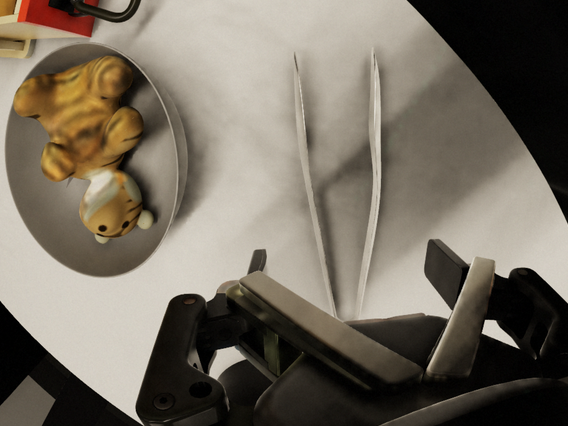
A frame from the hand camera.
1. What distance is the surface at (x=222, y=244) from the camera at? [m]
0.263 meters or so.
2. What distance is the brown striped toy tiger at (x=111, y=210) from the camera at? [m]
0.200 meters or so.
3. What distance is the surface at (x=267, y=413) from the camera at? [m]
0.065 meters or so.
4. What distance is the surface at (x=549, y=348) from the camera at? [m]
0.068 meters or so.
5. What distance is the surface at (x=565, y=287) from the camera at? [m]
0.250 meters or so.
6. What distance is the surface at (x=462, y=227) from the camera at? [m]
0.240 meters or so.
